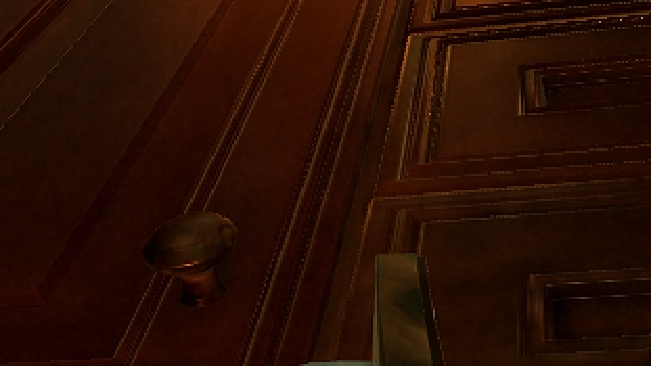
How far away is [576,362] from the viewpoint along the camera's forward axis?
0.346 m

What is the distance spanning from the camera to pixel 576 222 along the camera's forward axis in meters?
0.412

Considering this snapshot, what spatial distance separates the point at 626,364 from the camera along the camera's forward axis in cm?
34.2

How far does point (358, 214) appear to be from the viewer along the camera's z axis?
46.7 centimetres

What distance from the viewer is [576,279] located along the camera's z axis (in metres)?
0.384

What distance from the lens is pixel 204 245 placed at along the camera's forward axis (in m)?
0.389

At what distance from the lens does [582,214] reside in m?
0.416

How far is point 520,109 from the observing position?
0.502 metres

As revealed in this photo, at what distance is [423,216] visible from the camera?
43.3cm
